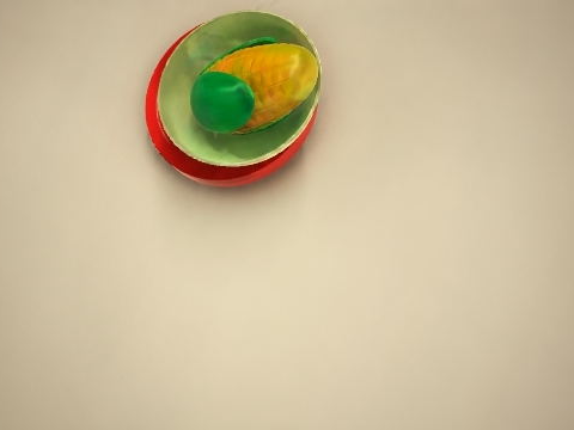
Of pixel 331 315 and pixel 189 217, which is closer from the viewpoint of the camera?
pixel 331 315

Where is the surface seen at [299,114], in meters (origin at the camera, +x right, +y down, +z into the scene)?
(0.006, -0.052, 0.275)

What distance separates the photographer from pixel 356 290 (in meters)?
0.265

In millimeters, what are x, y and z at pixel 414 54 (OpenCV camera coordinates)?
(68, -86, 287)

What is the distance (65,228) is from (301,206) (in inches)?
5.60

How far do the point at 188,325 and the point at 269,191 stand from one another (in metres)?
0.084

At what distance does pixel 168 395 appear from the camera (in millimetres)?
272

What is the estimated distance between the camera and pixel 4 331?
0.980 ft

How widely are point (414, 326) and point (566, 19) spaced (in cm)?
17.2

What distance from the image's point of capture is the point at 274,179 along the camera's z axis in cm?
28.7

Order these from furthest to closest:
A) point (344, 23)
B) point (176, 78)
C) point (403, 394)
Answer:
point (344, 23) → point (176, 78) → point (403, 394)

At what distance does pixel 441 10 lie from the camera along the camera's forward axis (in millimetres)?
289

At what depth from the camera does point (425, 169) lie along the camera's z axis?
27.2cm

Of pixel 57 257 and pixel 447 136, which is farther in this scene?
pixel 57 257

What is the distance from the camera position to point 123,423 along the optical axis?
273 mm

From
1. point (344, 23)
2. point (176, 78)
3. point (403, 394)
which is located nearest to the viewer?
point (403, 394)

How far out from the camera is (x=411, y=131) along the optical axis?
27.8cm

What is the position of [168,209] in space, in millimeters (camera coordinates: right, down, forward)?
(-67, -3, 295)

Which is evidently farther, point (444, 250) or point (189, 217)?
point (189, 217)

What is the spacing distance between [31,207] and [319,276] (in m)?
0.182

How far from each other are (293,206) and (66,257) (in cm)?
13.7

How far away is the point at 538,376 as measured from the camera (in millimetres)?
242

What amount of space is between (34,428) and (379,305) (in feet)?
0.653
